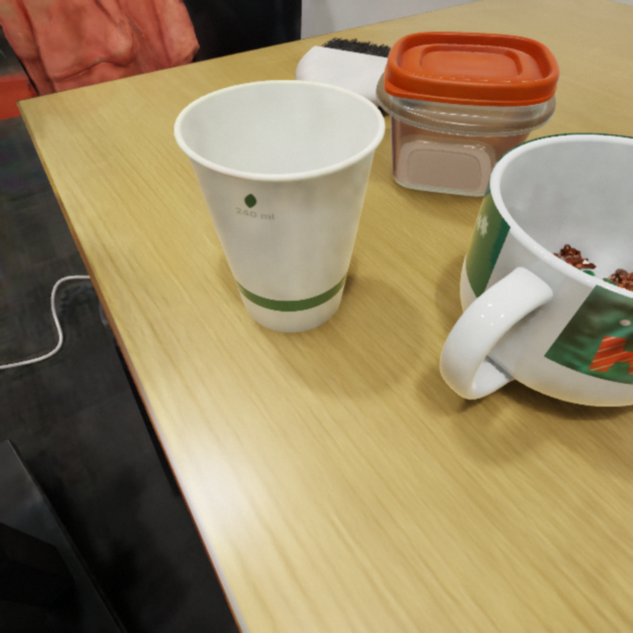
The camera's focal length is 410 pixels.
Q: How wide should I open the fingers to get around the white cup at 287,191?
A: Measured across, the white cup at 287,191 comes to 7.5 cm.
Q: The length of the white cup at 287,191 is what?
A: The longest side of the white cup at 287,191 is approximately 10.9 cm.
Q: Which is nearest the camera out of the red lid at 455,58 and the white cup at 287,191?
A: Of the red lid at 455,58 and the white cup at 287,191, nearest the camera position is the white cup.
